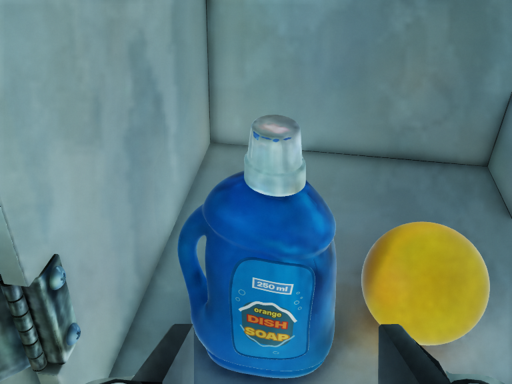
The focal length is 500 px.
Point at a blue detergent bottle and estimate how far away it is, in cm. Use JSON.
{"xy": [289, 245], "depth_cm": 19.7}
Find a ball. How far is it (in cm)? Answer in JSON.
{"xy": [420, 257], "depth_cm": 23.6}
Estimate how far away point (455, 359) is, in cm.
25.9
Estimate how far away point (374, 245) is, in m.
0.26
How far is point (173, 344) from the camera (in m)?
0.12
